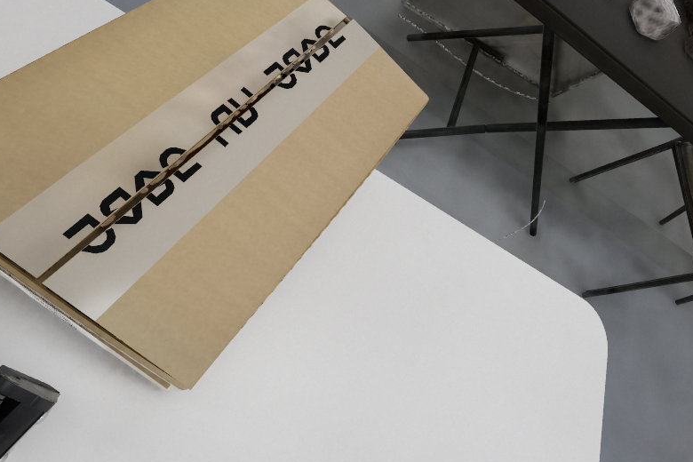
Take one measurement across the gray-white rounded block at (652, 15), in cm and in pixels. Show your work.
True size ≈ 8.7 cm
Edges: (636, 27), (673, 1)
Size in pixels = √((673 - 636)² + (27 - 1)²) = 45 px
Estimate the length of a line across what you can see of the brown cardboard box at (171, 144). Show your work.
True size ≈ 14.0 cm
Edges: (57, 48), (303, 254)
Size in pixels = √((303 - 57)² + (254 - 48)²) = 321 px
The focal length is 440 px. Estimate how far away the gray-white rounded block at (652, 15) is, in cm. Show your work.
Distance = focal length × true size / size in pixels = 440 × 8.7 / 45 = 85.1 cm
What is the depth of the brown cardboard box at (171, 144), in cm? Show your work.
Distance = focal length × true size / size in pixels = 440 × 14.0 / 321 = 19.2 cm
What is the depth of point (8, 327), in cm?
23.2
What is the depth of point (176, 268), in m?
0.186
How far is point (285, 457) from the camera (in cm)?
27.4
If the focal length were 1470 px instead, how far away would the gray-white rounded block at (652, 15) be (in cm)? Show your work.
Distance = focal length × true size / size in pixels = 1470 × 8.7 / 45 = 284.2 cm
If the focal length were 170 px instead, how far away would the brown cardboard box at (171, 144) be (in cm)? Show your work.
Distance = focal length × true size / size in pixels = 170 × 14.0 / 321 = 7.4 cm
